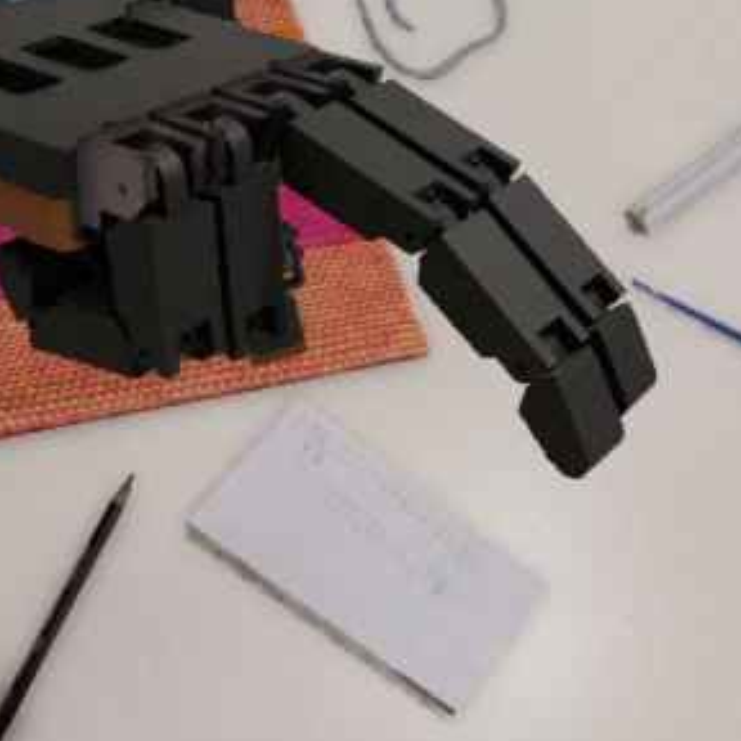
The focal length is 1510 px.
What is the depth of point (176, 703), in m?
0.784
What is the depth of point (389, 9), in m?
1.058
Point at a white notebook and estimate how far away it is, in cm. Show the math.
Location: (351, 508)
Endpoints: (242, 462), (498, 652)
Apparent span = sqrt((498 - 242)^2 + (652 - 462)^2) = 319 px
Actual span ≈ 17.7 cm
Depth = focal length * actual span / apparent span = 1510 * 17.7 / 319 = 83.8 cm
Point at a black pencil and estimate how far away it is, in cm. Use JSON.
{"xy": [63, 603], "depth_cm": 78.7}
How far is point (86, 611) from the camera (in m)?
0.798
